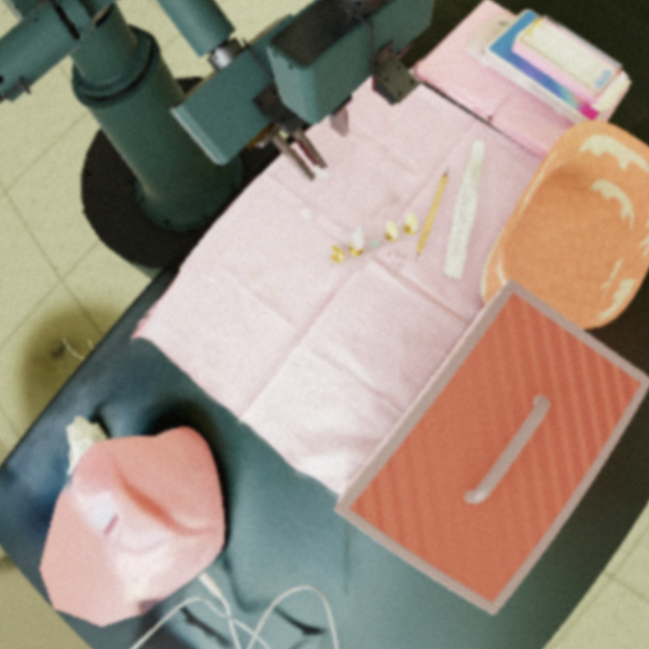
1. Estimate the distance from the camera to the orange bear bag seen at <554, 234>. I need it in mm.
574
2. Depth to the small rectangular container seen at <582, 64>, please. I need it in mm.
536
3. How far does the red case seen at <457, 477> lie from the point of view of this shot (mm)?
396
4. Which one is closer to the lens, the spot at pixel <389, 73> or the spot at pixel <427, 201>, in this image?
spot at pixel <389, 73>
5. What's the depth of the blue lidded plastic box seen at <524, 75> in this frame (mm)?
556
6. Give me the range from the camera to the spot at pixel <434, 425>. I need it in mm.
404
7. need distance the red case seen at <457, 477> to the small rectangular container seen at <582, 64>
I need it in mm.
485
